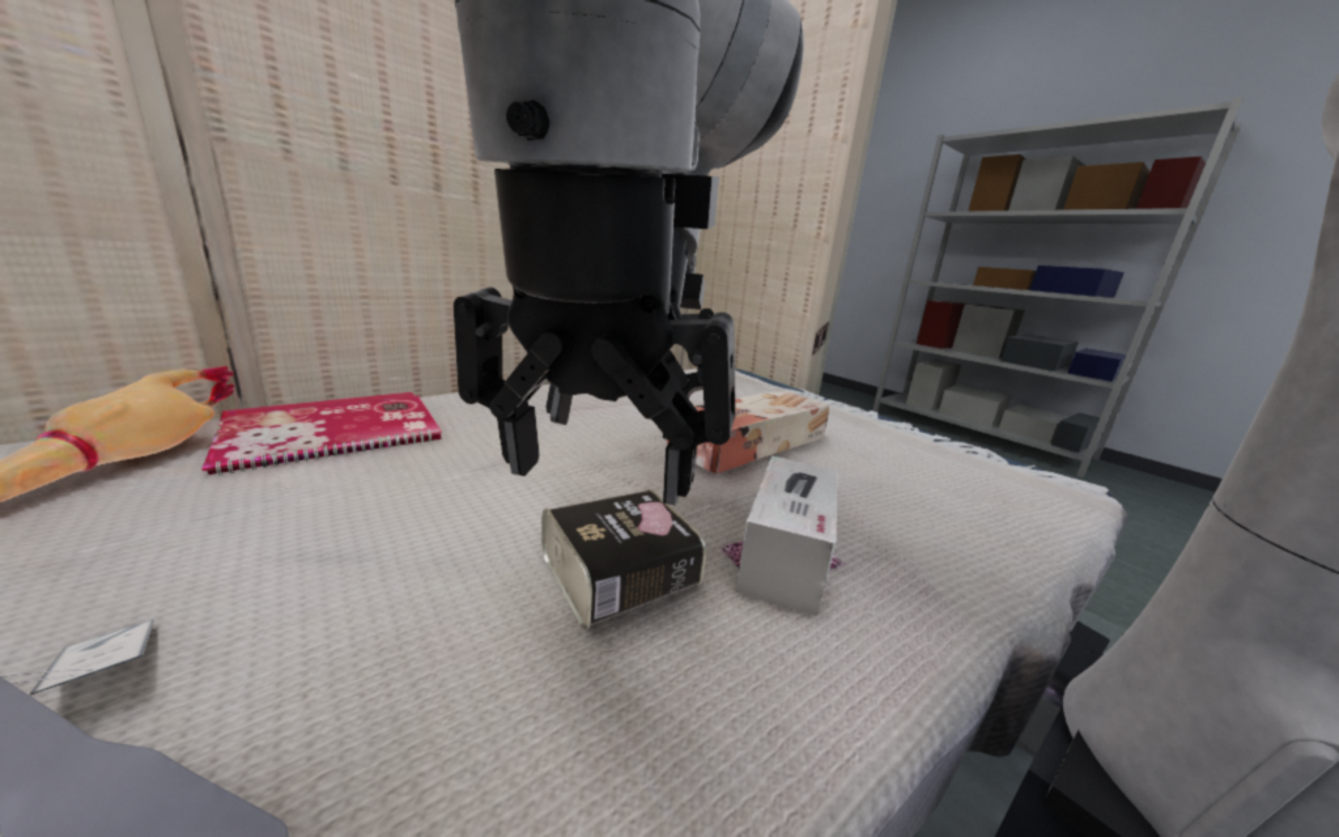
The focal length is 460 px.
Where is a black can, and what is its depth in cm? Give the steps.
Pixel: (624, 540)
Opposite edges: (552, 574), (686, 521)
Size in the image = √((686 − 552)² + (574 − 521)²) = 144 px
Real size ≈ 10.9 cm
Depth = focal length × real size / size in the image = 460 × 10.9 / 144 = 34.8 cm
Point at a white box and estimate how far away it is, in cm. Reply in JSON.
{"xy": [799, 509], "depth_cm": 35.4}
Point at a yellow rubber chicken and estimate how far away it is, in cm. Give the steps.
Pixel: (141, 427)
Opposite edges: (103, 396), (124, 458)
Size in the image = √((124 − 103)² + (458 − 396)²) = 65 px
Real size ≈ 6.1 cm
Depth = focal length × real size / size in the image = 460 × 6.1 / 65 = 43.2 cm
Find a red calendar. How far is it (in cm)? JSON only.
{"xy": [324, 430], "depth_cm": 53.6}
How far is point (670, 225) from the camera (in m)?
0.196
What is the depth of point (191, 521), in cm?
37.9
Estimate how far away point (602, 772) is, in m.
0.221
